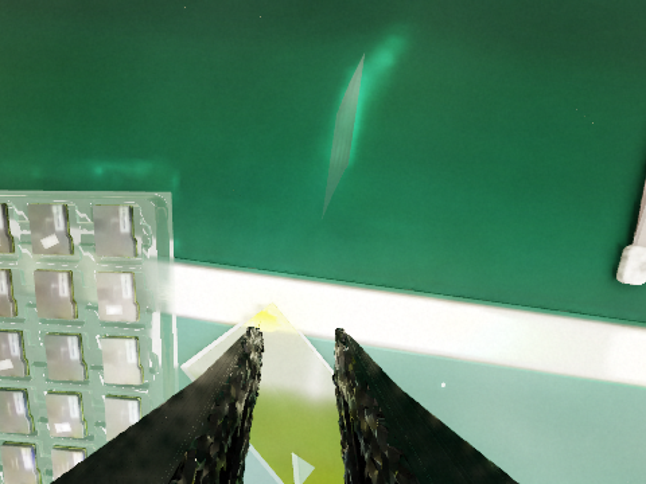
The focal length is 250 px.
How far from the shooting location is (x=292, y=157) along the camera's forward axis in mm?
147

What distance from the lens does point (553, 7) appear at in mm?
150

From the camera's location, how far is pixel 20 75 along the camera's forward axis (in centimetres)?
12.6

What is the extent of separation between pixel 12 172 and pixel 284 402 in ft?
0.74

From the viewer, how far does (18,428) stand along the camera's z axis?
0.450 feet

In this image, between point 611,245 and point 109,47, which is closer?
point 109,47

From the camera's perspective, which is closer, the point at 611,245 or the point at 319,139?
the point at 319,139

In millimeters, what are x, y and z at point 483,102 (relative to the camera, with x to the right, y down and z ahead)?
(83, -76, 153)

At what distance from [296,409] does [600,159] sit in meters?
0.22

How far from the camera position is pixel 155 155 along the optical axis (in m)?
0.14

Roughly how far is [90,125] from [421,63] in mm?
195

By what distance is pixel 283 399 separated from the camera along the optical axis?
0.519 feet

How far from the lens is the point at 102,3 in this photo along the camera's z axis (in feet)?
0.42

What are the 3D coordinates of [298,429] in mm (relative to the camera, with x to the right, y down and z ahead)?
(-19, 120, 161)

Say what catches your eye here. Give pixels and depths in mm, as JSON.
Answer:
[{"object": "clear plastic module tray", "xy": [158, 307], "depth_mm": 138}, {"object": "silver module", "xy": [123, 369], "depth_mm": 139}]

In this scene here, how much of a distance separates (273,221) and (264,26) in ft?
0.35

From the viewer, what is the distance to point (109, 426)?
0.14 metres
